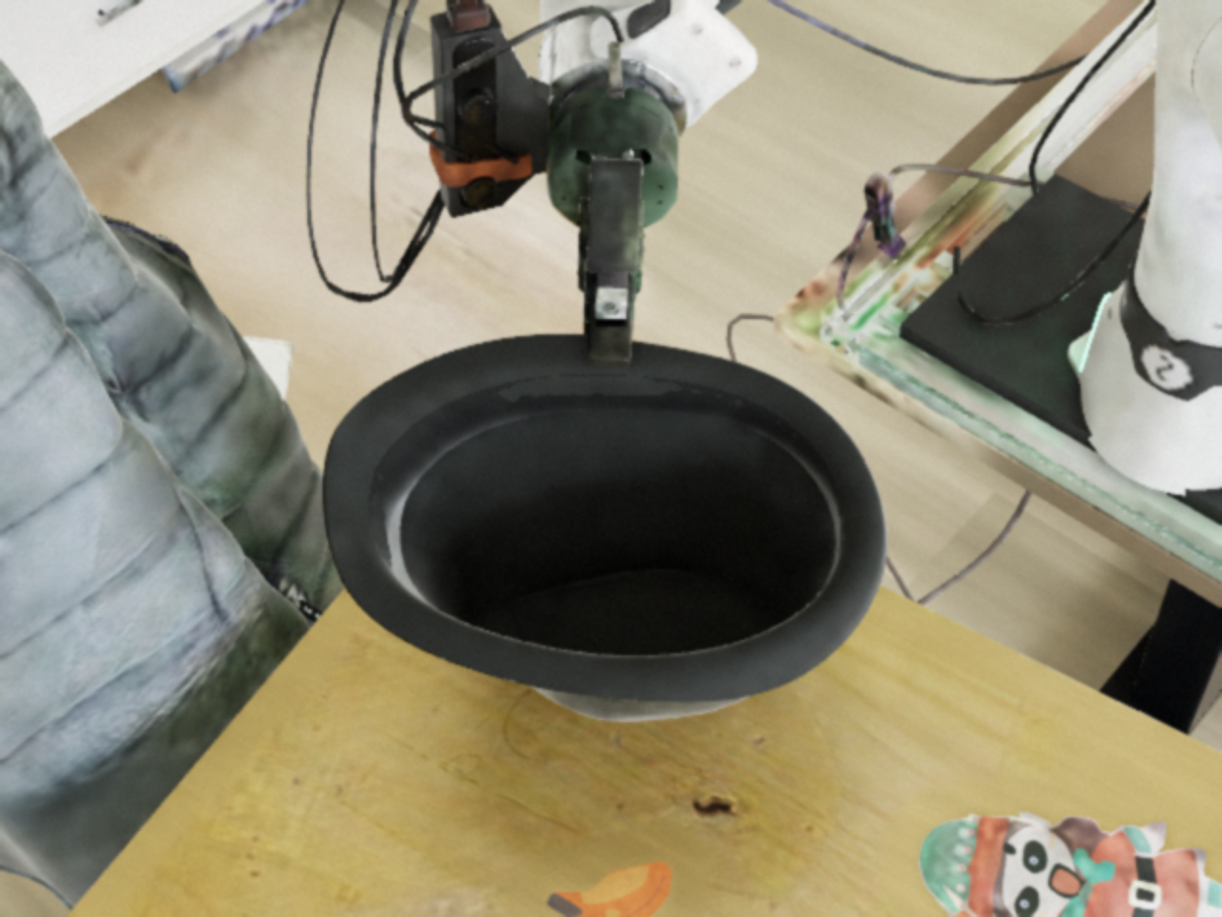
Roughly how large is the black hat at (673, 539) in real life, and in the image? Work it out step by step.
Real span: about 27.9 cm
Edges: (323, 481), (883, 574)
Span in the image = sqrt((883 - 323)^2 + (574 - 481)^2) = 568 px
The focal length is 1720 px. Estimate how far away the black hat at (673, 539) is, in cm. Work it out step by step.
Depth = focal length * real span / span in the image = 1720 * 27.9 / 568 = 84.5 cm
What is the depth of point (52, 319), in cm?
84.5
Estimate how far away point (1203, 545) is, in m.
1.18
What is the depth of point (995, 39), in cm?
263.7
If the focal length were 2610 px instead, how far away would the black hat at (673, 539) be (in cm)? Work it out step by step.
Depth = focal length * real span / span in the image = 2610 * 27.9 / 568 = 128.2 cm
